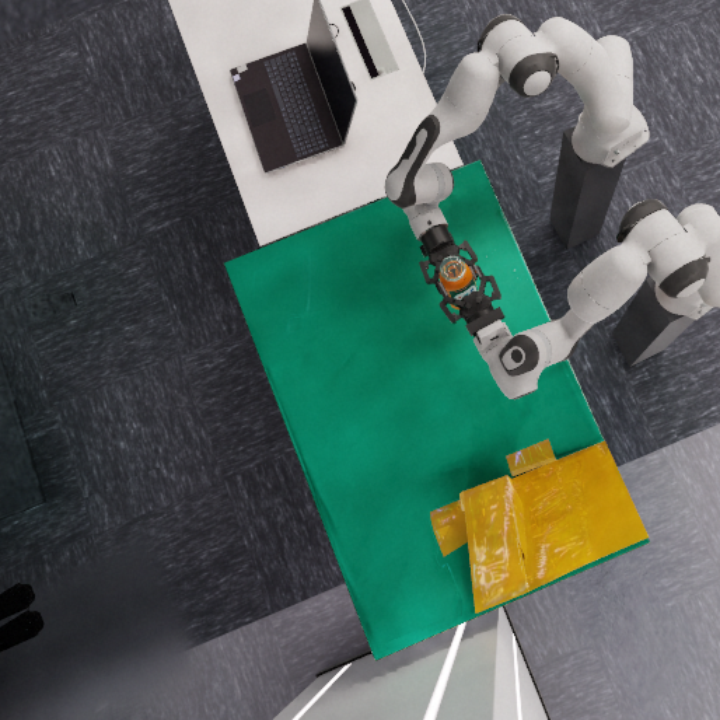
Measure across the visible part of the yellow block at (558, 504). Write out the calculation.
Physical span ~ 45.2 cm
Opposite edges: (467, 546), (621, 476)
Apparent span = sqrt((621 - 467)**2 + (546 - 476)**2) = 169 px
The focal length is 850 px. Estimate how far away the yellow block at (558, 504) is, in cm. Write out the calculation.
Depth = focal length * physical span / apparent span = 850 * 45.2 / 169 = 227.3 cm
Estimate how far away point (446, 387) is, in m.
2.348
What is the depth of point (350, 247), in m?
2.446
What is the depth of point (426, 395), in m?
2.344
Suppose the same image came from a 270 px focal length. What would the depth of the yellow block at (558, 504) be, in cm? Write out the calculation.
Depth = focal length * physical span / apparent span = 270 * 45.2 / 169 = 72.2 cm
